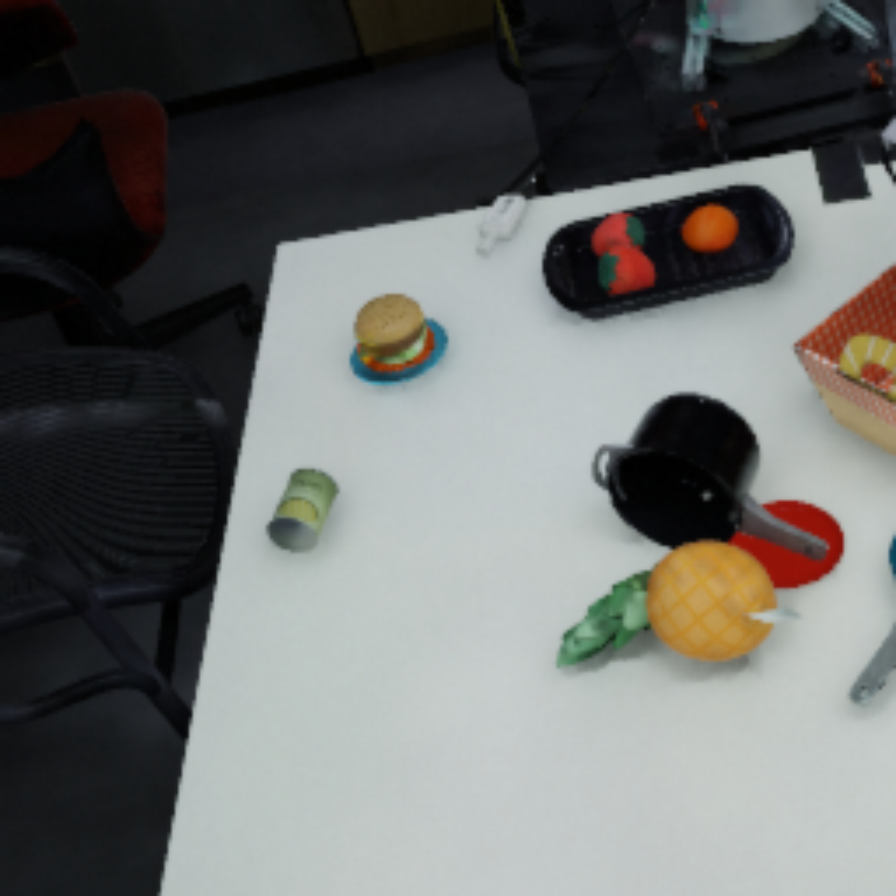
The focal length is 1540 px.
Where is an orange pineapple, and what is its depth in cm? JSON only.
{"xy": [687, 589], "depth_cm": 115.7}
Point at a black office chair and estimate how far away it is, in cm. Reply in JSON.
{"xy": [99, 523], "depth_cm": 188.3}
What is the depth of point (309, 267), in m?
1.698
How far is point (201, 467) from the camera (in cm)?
199.8
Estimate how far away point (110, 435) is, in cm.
200.9
